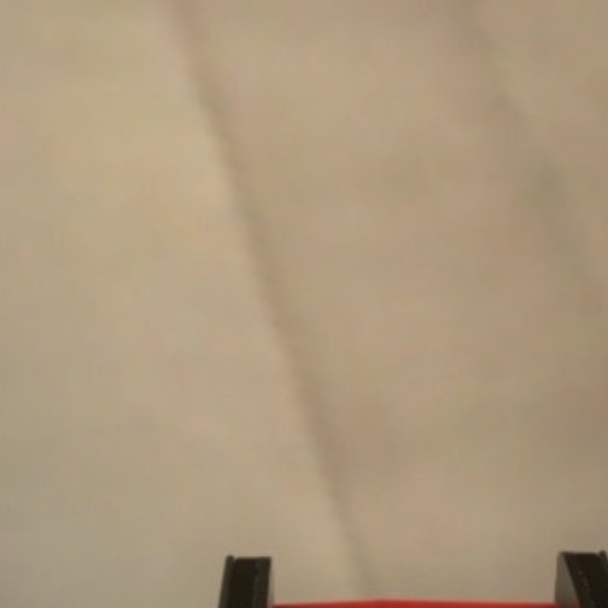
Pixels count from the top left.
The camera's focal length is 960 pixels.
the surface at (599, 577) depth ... 13.7cm
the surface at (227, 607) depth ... 13.5cm
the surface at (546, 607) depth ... 14.5cm
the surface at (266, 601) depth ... 13.5cm
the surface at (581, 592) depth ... 13.4cm
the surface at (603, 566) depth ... 13.9cm
